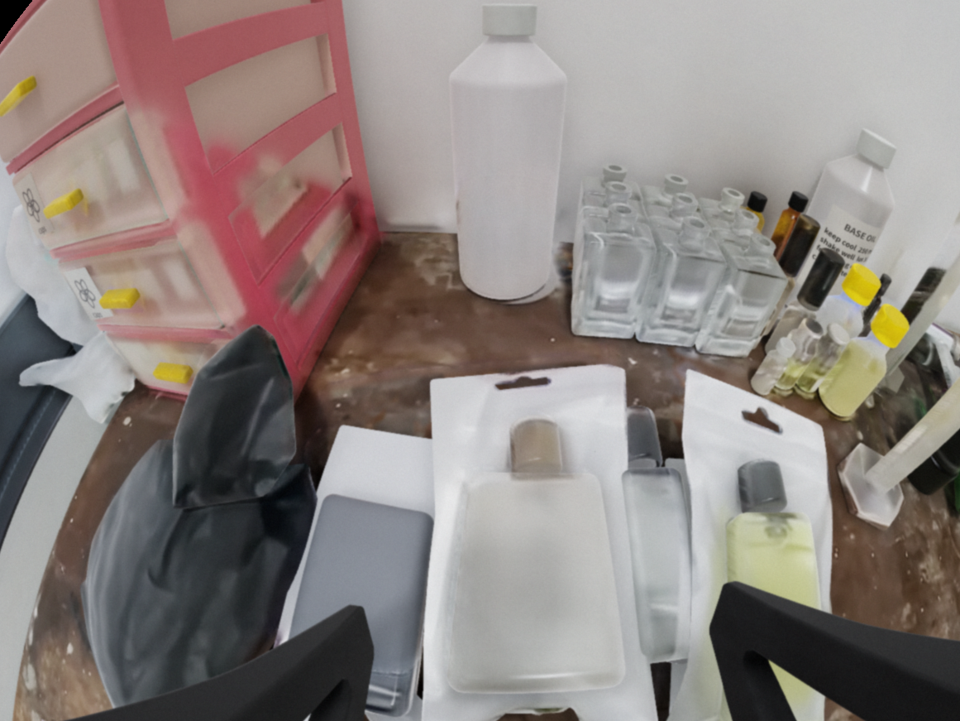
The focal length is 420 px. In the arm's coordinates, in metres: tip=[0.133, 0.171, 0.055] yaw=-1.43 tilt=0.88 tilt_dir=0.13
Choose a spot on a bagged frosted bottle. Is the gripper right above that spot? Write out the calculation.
Bagged frosted bottle: pixel (506, 646)
Going straight down, the gripper lands at: (533, 641)
Offset right in the picture ≈ -0.007 m
Offset up in the picture ≈ -0.002 m
Picture right, in the arm's axes = (cos(yaw), sin(yaw)) = (cos(-1.43), sin(-1.43)) = (0.140, -0.990)
Picture up, in the arm's axes = (-sin(yaw), cos(yaw)) = (0.990, 0.140)
Move = offset right × picture right + offset up × picture up = -0.007 × (0.140, -0.990) + (-0.002) × (0.990, 0.140) = (-0.003, 0.007) m
New position = tip + move = (0.133, 0.171) + (-0.003, 0.007) = (0.130, 0.178) m
Length of the move = √((-0.003)² + 0.007²) = 0.008 m
Lined up (within 0.02 m)? 0.008 < 0.02, so yes
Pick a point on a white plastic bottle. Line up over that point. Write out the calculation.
White plastic bottle: pixel (493, 224)
Going straight down, the gripper lands at: (533, 641)
Offset right in the picture ≈ -0.014 m
Offset up in the picture ≈ 0.187 m
Picture right, in the arm's axes = (cos(yaw), sin(yaw)) = (cos(-1.43), sin(-1.43)) = (0.140, -0.990)
Picture up, in the arm's axes = (-sin(yaw), cos(yaw)) = (0.990, 0.140)
Move = offset right × picture right + offset up × picture up = -0.014 × (0.140, -0.990) + 0.187 × (0.990, 0.140) = (0.183, 0.040) m
New position = tip + move = (0.133, 0.171) + (0.183, 0.040) = (0.316, 0.211) m
Length of the move = √(0.183² + 0.040²) = 0.187 m
Lined up before moving (within 0.02 m)? 0.187 ≥ 0.02, so no
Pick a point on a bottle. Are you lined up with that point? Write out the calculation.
Bottle: pixel (671, 586)
Going straight down, the gripper lands at: (533, 641)
Offset right in the picture ≈ 0.044 m
Offset up in the picture ≈ 0.014 m
Picture right, in the arm's axes = (cos(yaw), sin(yaw)) = (cos(-1.43), sin(-1.43)) = (0.140, -0.990)
Picture up, in the arm's axes = (-sin(yaw), cos(yaw)) = (0.990, 0.140)
Move = offset right × picture right + offset up × picture up = 0.044 × (0.140, -0.990) + 0.014 × (0.990, 0.140) = (0.020, -0.042) m
New position = tip + move = (0.133, 0.171) + (0.020, -0.042) = (0.153, 0.129) m
Length of the move = √(0.020² + (-0.042)²) = 0.047 m
Lined up (within 0.02 m)? 0.047 ≥ 0.02, so no
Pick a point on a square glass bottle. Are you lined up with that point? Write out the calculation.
Square glass bottle: pixel (732, 311)
Going straight down, the gripper lands at: (533, 641)
Offset right in the picture ≈ 0.111 m
Offset up in the picture ≈ 0.145 m
Picture right, in the arm's axes = (cos(yaw), sin(yaw)) = (cos(-1.43), sin(-1.43)) = (0.140, -0.990)
Picture up, in the arm's axes = (-sin(yaw), cos(yaw)) = (0.990, 0.140)
Move = offset right × picture right + offset up × picture up = 0.111 × (0.140, -0.990) + 0.145 × (0.990, 0.140) = (0.159, -0.090) m
New position = tip + move = (0.133, 0.171) + (0.159, -0.090) = (0.292, 0.081) m
Length of the move = √(0.159² + (-0.090)²) = 0.183 m
Lined up (within 0.02 m)? 0.183 ≥ 0.02, so no
